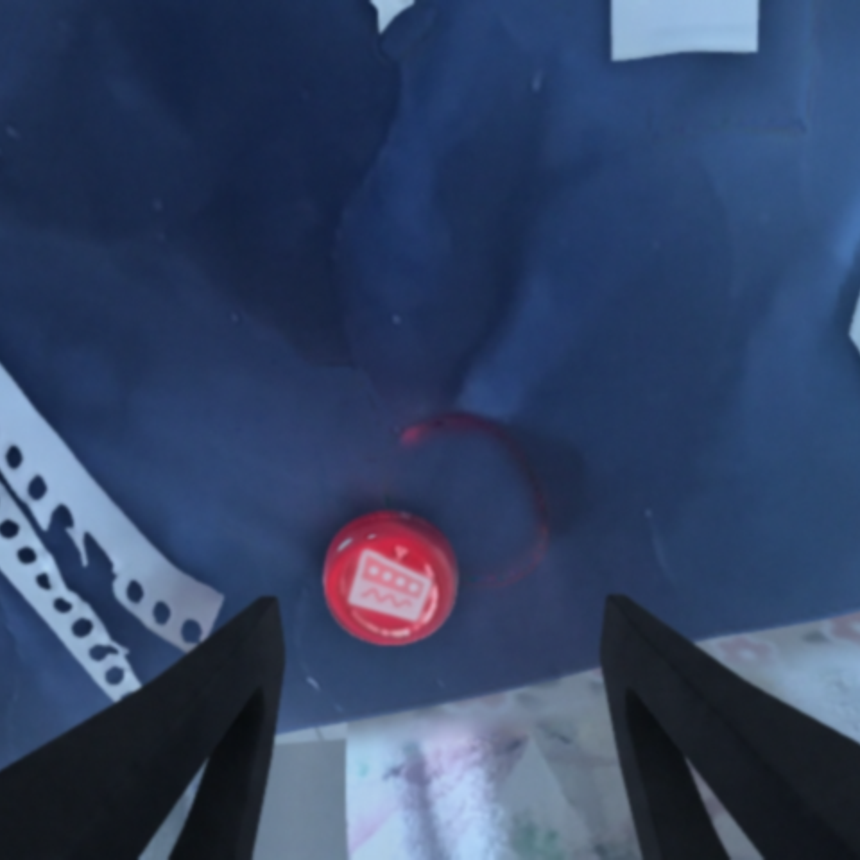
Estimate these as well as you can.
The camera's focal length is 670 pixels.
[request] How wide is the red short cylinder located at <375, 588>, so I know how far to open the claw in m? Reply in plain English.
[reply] A grasp on the red short cylinder located at <375, 588> requires a jaw opening of about 0.035 m.
